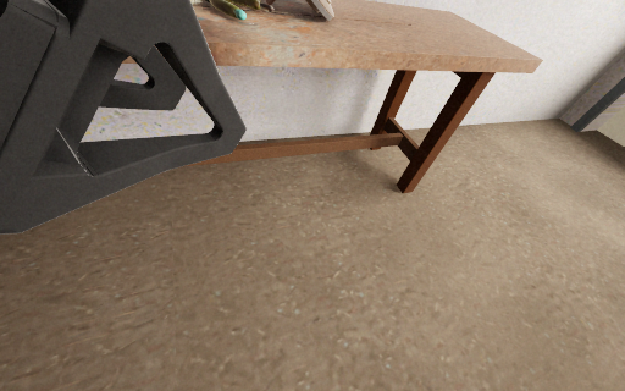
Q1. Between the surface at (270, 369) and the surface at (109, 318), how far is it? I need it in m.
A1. Approx. 0.371 m.

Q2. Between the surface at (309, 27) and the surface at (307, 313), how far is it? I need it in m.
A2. Approx. 0.636 m.

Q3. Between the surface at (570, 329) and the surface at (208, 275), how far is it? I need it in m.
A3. Approx. 1.034 m.

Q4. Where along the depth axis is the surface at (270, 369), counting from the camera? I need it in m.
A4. Approx. 0.557 m.

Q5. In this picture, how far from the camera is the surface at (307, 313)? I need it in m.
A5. Approx. 0.646 m.

